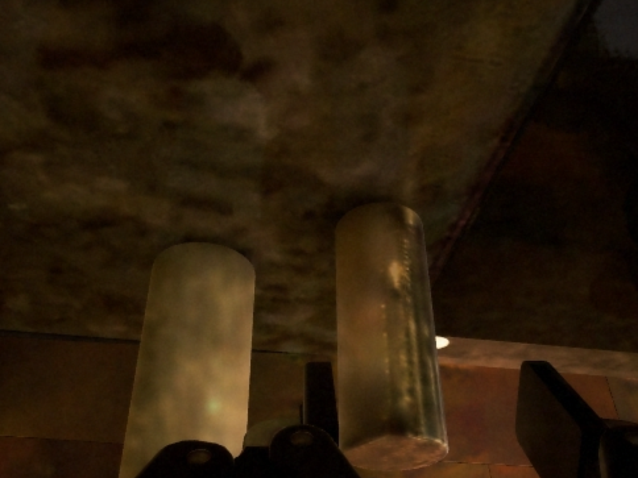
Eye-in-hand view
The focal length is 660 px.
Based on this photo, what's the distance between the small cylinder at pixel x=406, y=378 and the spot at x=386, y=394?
7 millimeters
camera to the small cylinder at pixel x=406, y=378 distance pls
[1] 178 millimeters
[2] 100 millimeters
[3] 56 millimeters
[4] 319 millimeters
1
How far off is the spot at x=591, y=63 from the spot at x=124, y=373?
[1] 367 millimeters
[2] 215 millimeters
2
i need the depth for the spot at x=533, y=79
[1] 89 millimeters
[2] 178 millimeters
2
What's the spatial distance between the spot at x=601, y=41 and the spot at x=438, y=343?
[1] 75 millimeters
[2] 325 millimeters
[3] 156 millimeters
3
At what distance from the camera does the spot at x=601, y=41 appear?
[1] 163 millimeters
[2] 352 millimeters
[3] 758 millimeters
1
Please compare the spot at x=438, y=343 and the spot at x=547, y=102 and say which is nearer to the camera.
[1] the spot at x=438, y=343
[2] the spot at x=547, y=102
2
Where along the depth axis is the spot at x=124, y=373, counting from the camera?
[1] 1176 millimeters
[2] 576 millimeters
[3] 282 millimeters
3
